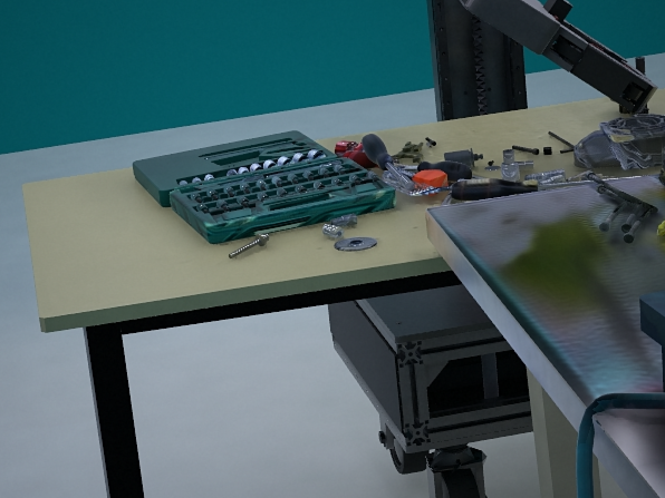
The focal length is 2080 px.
Is pixel column 599, row 188 nearer than 3 m to the camera or not? True or false?
true
Checking: how far is the grey cast housing seen at column 655, row 145 from my camera right now? Reply in plain English.
Roughly 2.62 m from the viewpoint.
How far is pixel column 449, row 335 from where the picture was taken? Reply in plain English.
It's roughly 3.06 m from the lens.
